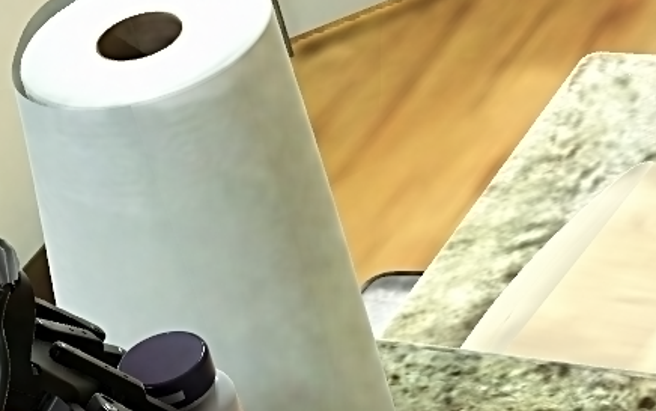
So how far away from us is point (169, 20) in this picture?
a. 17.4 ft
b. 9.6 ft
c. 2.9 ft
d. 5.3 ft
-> d
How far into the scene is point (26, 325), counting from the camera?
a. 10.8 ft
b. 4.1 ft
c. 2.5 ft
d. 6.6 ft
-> b
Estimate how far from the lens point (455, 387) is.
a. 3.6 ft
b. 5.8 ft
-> b
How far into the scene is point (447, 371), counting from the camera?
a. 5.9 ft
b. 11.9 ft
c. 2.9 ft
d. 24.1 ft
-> a
